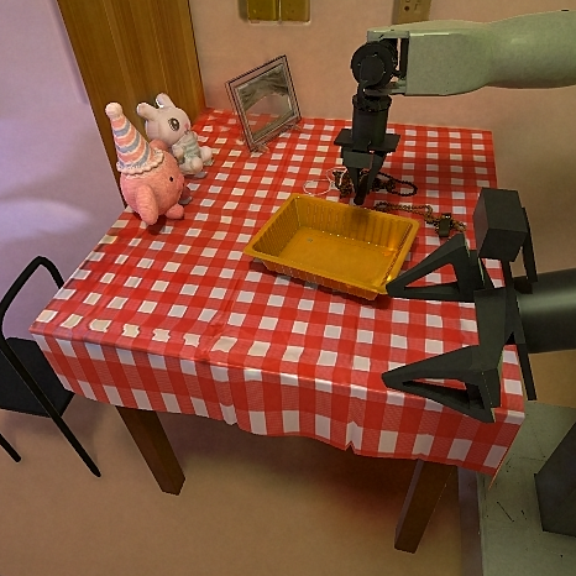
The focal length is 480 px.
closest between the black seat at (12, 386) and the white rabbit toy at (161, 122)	white rabbit toy
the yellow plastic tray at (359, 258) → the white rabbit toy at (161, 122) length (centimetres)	51.2
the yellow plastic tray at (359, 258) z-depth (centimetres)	88.7
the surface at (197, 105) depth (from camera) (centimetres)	130.1
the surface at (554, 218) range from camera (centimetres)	134.4
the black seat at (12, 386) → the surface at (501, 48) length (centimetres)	126.0
